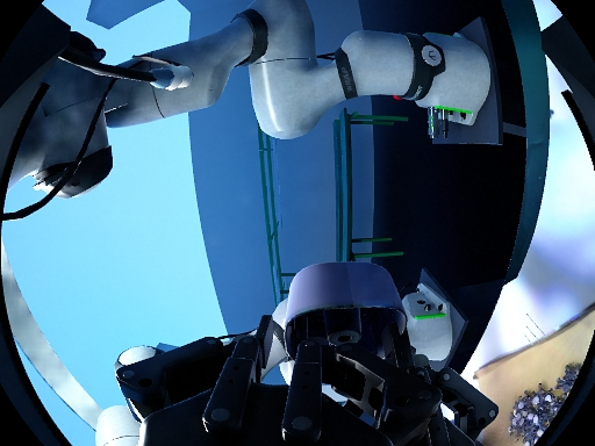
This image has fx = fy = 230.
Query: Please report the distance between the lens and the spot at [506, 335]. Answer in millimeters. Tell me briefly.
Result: It's roughly 239 millimetres from the lens.
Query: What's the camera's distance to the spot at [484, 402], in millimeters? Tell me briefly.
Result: I'd say 81 millimetres.
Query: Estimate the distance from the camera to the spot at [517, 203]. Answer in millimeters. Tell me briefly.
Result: 808 millimetres or so.
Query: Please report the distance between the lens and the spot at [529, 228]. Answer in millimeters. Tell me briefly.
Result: 216 millimetres or so.
